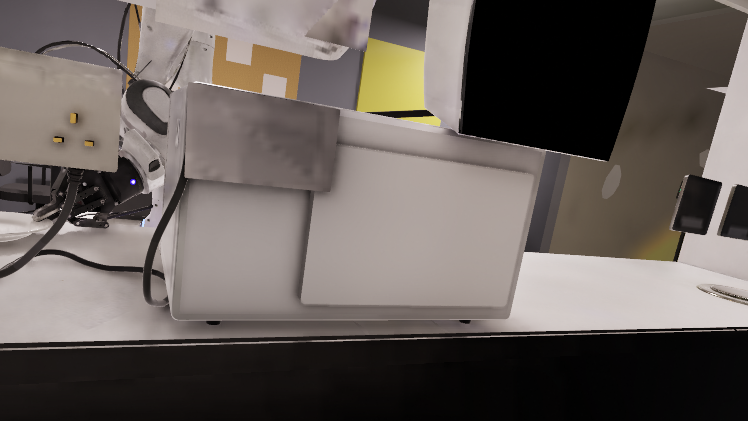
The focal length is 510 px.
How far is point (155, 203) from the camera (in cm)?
128.8
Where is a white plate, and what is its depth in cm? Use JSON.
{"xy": [10, 230], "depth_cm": 79.9}
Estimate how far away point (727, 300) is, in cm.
118.0
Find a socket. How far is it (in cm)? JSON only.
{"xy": [35, 102], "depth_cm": 41.2}
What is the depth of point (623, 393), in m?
0.83
